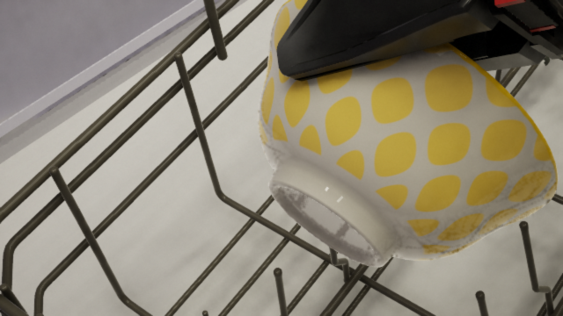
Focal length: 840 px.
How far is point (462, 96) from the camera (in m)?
0.263
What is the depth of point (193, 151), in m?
0.602
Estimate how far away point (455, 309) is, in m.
0.503
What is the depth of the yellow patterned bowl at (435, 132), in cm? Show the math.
Physical span ≈ 10.7 cm
Opposite edges: (258, 109), (552, 198)
Apparent span = √((552 − 258)² + (198 − 109)²) = 307 px
Depth = focal length × physical span / apparent span = 840 × 10.7 / 307 = 29.3 cm
